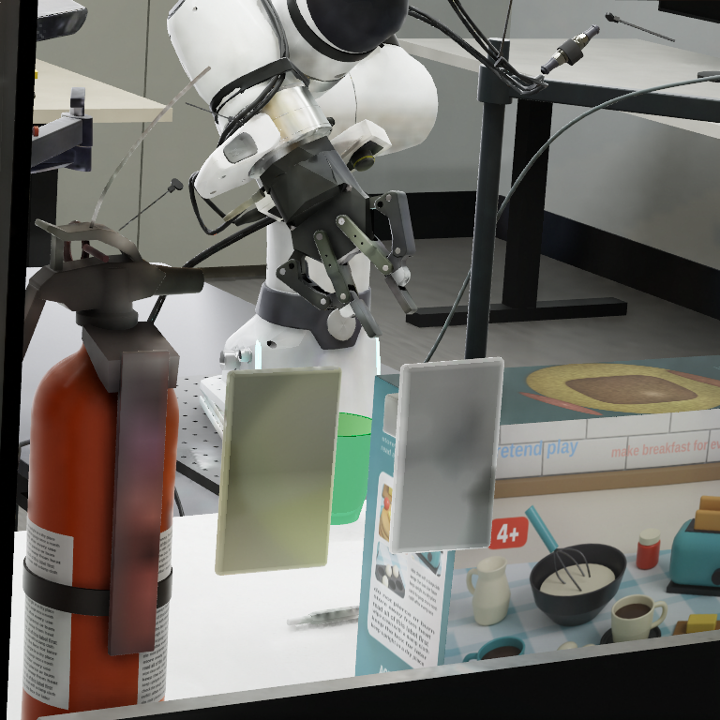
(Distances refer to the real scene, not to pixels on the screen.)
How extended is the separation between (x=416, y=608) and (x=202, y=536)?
501 mm

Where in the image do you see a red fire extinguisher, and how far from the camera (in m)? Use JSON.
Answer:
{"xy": [87, 638], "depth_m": 1.485}

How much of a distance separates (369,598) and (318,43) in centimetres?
81.8

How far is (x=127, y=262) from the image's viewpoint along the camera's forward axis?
4.837ft

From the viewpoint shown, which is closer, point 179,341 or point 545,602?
point 545,602

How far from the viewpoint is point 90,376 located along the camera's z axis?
1467 millimetres

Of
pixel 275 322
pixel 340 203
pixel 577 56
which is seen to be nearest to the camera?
pixel 340 203

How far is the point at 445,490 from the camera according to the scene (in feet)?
5.03

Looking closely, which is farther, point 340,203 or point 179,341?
point 179,341

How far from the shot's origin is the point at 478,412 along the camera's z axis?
1532mm

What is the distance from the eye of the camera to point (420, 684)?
155.5 cm

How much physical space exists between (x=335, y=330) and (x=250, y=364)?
0.11m

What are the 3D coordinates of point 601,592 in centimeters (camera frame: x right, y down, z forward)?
(15.1, 14.5, 167.3)

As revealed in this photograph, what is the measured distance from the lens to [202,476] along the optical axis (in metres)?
2.75

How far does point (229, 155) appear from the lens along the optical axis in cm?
235.4

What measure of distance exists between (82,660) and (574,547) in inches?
13.20

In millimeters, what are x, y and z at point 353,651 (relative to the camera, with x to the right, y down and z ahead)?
(-4, 206, 1898)

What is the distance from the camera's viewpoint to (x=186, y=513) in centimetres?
265.5
